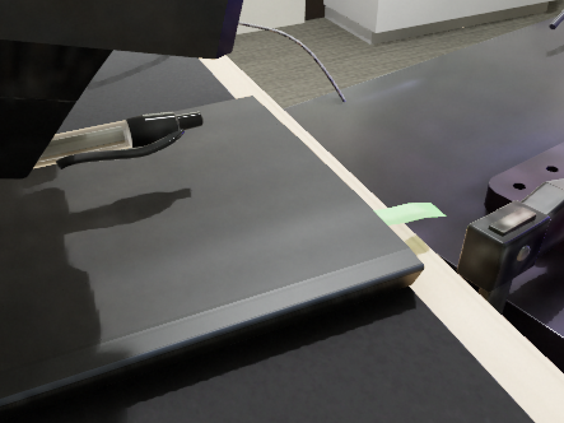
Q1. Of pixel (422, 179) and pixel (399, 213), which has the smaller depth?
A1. pixel (399, 213)

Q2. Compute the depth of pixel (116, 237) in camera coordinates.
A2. ~206 millimetres

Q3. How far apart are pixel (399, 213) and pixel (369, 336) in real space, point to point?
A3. ~54 millimetres

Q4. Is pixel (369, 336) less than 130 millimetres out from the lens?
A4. no

